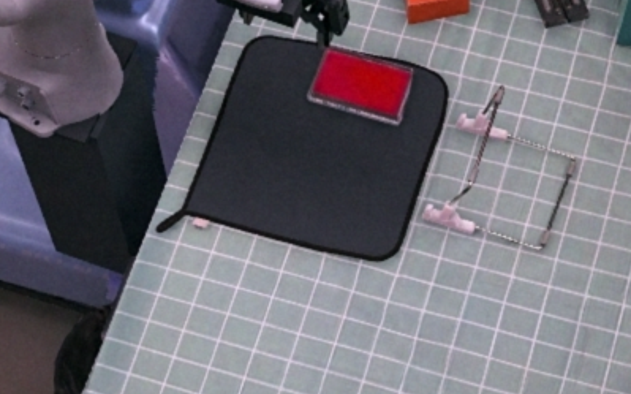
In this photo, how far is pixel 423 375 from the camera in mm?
2099

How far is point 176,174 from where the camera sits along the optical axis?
2.245m

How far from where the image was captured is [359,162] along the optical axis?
2238 mm

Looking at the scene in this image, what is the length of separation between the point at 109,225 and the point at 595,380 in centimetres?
79.1

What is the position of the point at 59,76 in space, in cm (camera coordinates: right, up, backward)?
(-32.9, 15.5, -220.5)

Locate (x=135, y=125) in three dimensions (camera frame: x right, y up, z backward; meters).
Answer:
(-0.254, 0.100, -2.415)

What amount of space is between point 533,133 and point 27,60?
0.663 meters

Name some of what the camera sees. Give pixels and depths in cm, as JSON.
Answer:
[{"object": "wire stand", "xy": [467, 124], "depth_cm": 225.3}, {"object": "red ink pad case", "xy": [372, 90], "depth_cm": 227.8}, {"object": "black mat", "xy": [296, 192], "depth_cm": 222.2}]

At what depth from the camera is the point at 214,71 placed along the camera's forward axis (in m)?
2.318

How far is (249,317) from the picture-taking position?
2.145 metres

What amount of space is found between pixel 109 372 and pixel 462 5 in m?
0.687

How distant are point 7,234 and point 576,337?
1016 millimetres

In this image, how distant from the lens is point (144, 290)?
2.167m

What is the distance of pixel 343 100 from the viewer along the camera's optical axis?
7.455ft

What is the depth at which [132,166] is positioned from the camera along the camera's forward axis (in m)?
2.460

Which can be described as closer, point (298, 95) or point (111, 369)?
point (111, 369)

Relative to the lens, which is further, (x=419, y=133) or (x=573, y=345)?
(x=419, y=133)

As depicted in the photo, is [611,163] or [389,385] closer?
[389,385]
